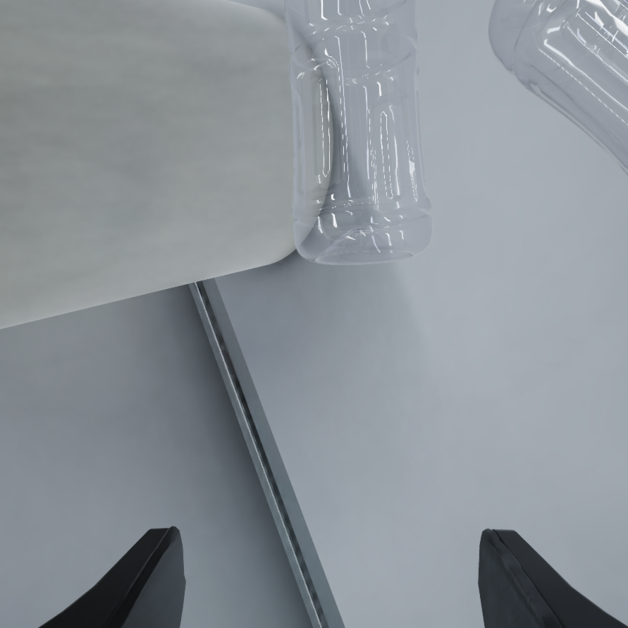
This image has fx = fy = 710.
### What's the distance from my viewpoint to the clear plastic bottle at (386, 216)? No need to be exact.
about 29 cm

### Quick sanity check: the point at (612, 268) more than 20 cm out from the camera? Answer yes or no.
yes

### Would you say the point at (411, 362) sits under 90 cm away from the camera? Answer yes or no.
yes

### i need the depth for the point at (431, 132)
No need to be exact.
about 35 cm

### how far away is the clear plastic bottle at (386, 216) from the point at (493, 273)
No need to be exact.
about 7 cm

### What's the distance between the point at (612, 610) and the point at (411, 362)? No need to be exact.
about 15 cm

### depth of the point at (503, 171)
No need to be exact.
about 32 cm

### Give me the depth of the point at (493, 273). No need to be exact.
about 34 cm

